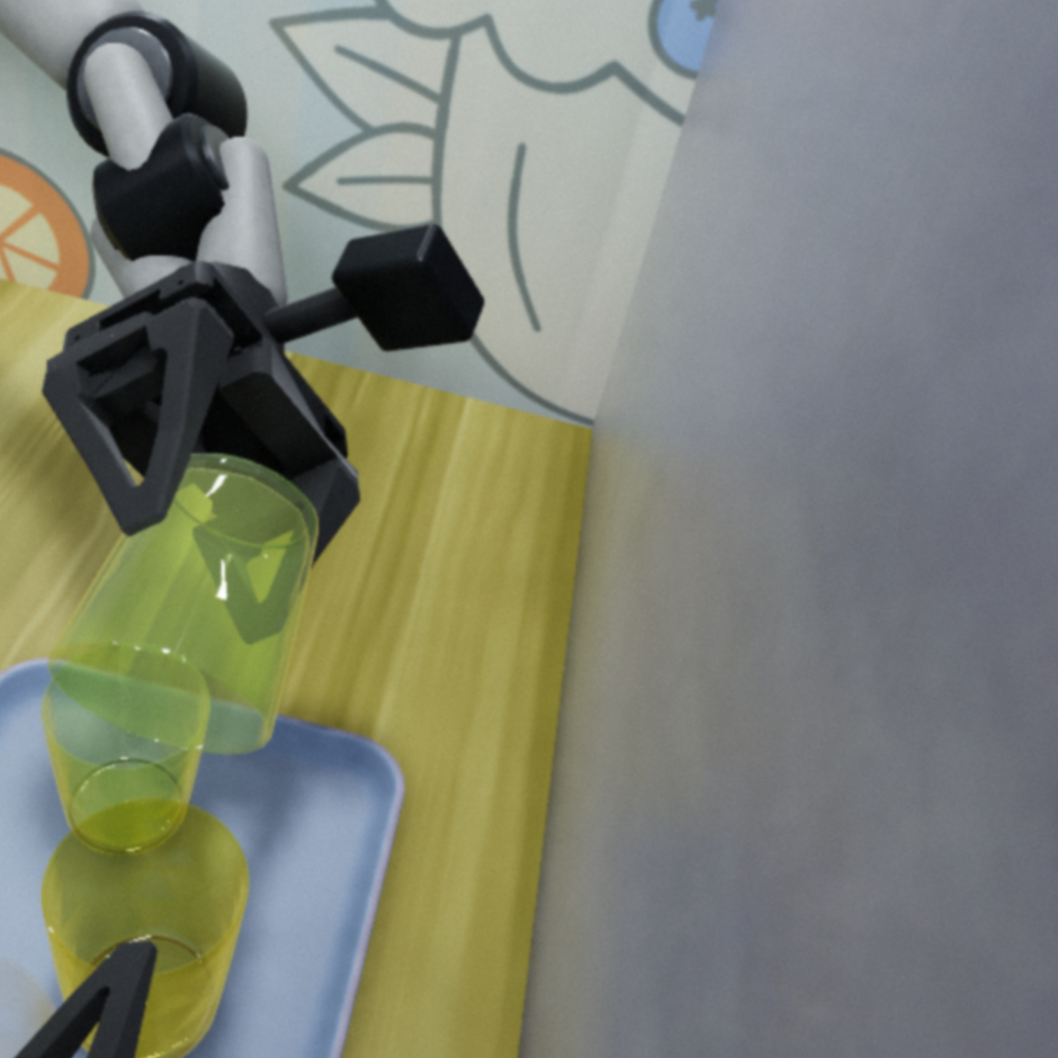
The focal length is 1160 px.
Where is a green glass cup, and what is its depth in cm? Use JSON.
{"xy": [189, 681], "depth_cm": 39.4}
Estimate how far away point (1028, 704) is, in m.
0.14
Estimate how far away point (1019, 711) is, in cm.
14.5
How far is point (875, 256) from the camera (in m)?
0.25
